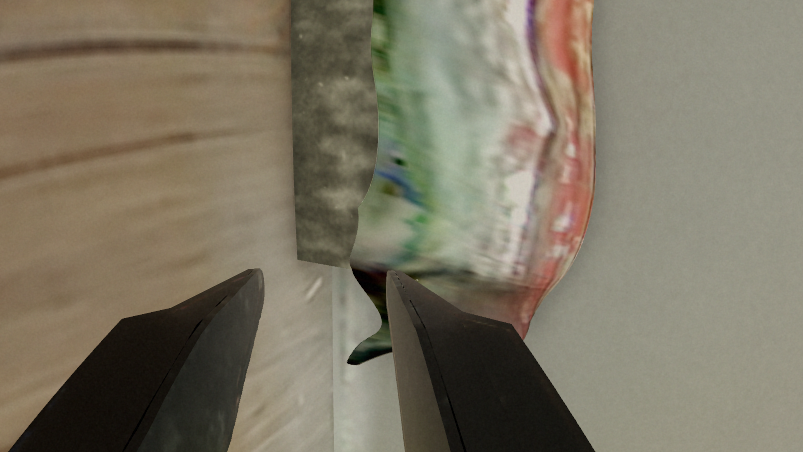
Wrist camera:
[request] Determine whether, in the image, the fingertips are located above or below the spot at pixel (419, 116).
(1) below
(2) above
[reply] (1)
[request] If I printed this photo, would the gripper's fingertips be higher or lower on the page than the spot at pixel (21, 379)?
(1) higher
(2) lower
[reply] (1)
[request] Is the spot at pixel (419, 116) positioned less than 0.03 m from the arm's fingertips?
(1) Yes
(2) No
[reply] (2)
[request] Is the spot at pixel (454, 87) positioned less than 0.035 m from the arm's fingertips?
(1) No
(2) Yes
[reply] (1)
